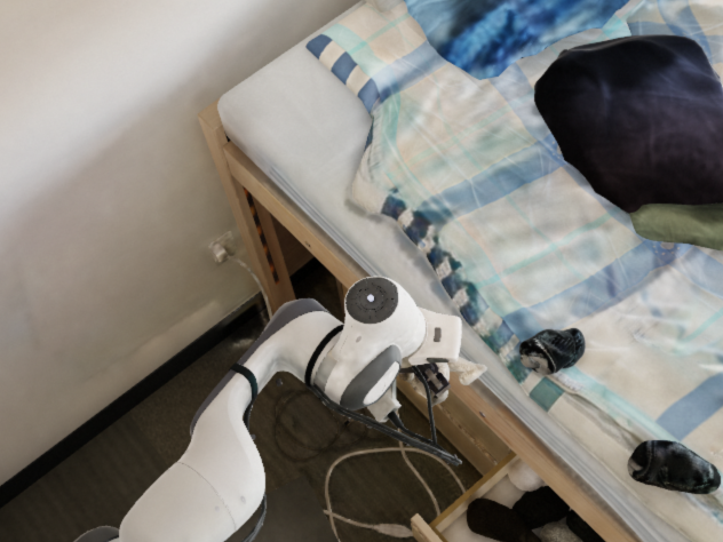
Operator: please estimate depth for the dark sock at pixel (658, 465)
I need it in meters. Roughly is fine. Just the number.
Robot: 1.5
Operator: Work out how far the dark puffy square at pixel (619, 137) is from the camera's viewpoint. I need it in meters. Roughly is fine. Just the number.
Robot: 1.8
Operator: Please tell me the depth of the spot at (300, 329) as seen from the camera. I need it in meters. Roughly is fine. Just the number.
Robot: 1.4
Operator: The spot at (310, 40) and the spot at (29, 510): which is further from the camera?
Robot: spot at (29, 510)
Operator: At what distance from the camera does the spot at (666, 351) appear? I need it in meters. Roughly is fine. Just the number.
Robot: 1.7
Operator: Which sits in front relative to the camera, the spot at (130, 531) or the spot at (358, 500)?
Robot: spot at (130, 531)
